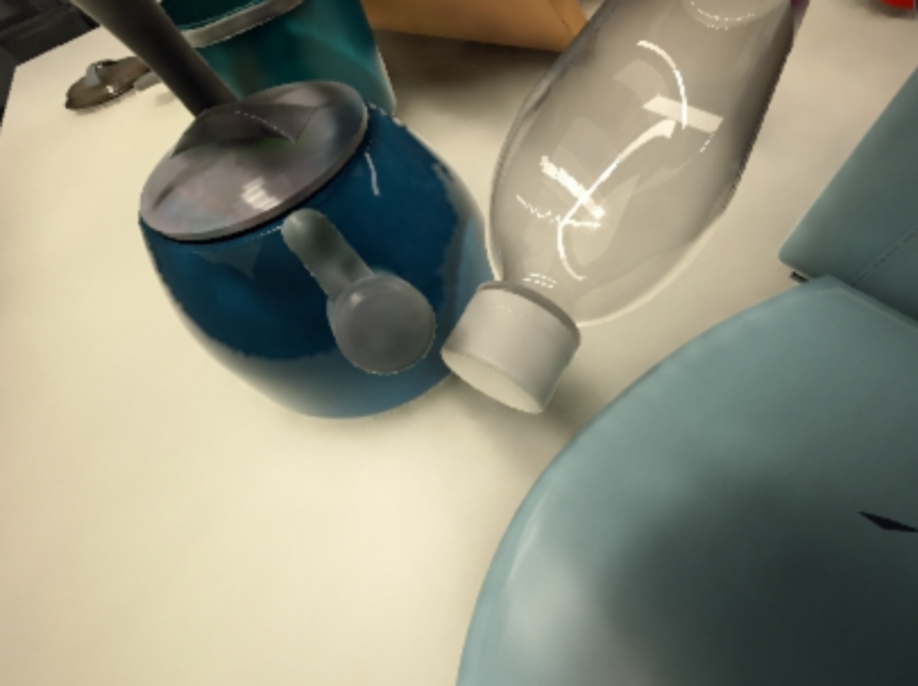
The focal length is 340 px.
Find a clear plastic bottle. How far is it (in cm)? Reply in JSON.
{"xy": [683, 121], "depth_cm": 8.0}
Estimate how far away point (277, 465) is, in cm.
13.3
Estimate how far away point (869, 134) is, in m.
0.065
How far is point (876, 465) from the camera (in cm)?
6.2
